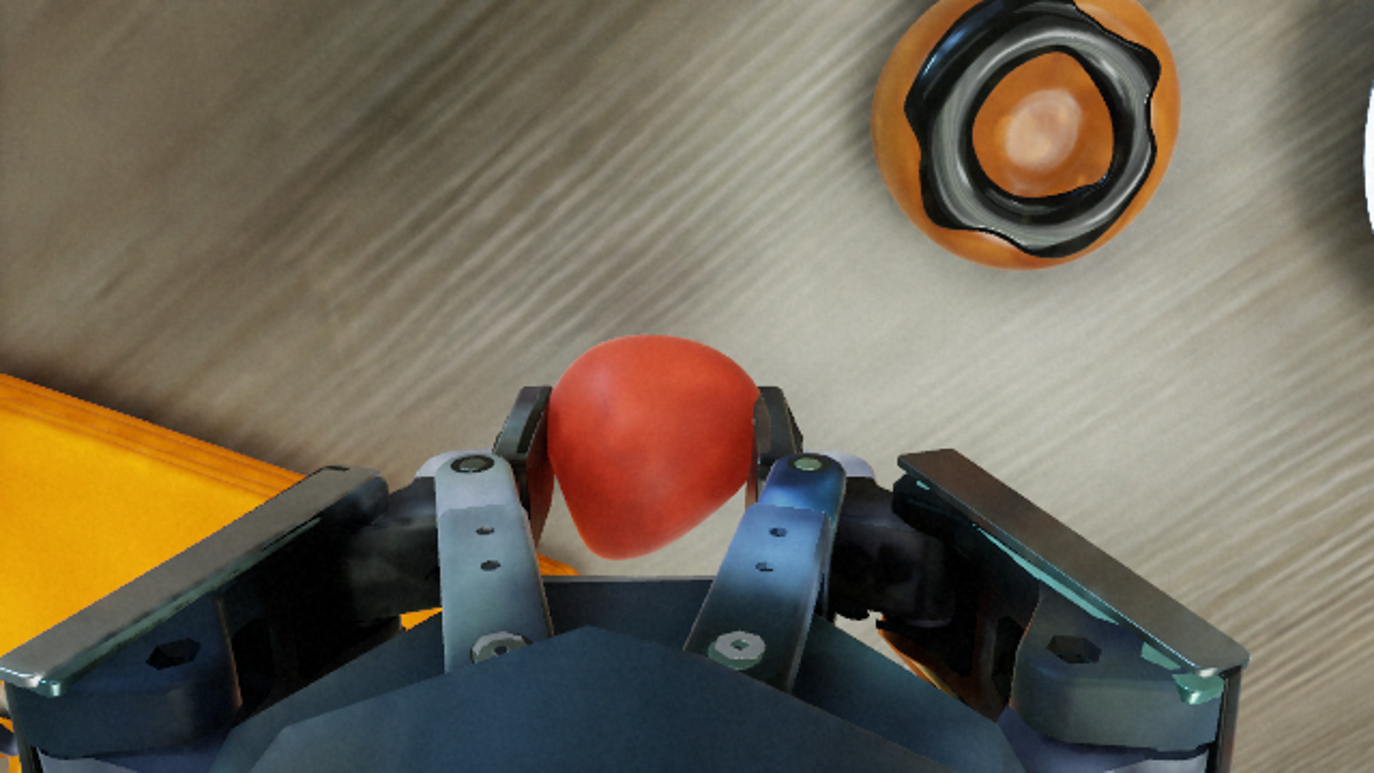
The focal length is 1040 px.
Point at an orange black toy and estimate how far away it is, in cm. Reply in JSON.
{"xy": [1070, 155], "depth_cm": 20.9}
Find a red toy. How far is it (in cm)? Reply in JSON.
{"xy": [632, 458], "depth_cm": 18.0}
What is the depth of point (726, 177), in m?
0.233
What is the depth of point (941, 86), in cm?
20.0
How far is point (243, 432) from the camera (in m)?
0.254
